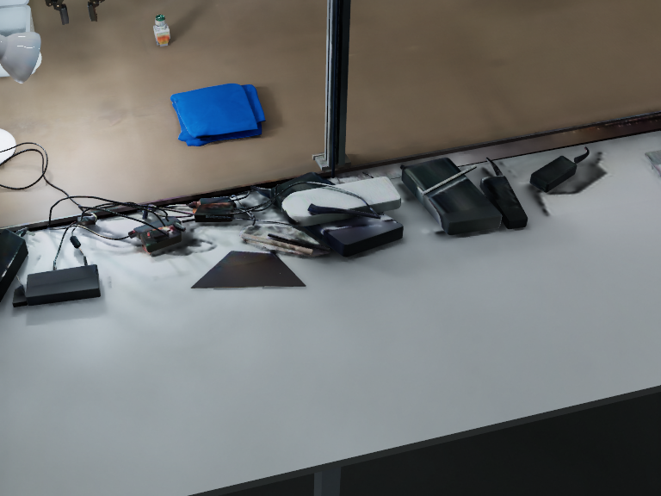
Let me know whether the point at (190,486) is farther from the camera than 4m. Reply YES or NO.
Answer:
NO
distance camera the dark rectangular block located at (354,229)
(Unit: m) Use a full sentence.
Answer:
The camera depth at the dark rectangular block located at (354,229) is 2.34m.
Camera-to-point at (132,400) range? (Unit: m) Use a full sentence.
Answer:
The camera is separated from the point at (132,400) by 2.07m.
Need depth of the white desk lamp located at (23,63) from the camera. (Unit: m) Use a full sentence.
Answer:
Judging by eye, the white desk lamp located at (23,63) is 2.27m from the camera.
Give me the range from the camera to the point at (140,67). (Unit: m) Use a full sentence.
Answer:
Measured from the camera, the point at (140,67) is 2.75m away.
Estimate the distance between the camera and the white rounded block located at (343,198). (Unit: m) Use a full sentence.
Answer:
From where the picture was taken, the white rounded block located at (343,198) is about 2.36m away.
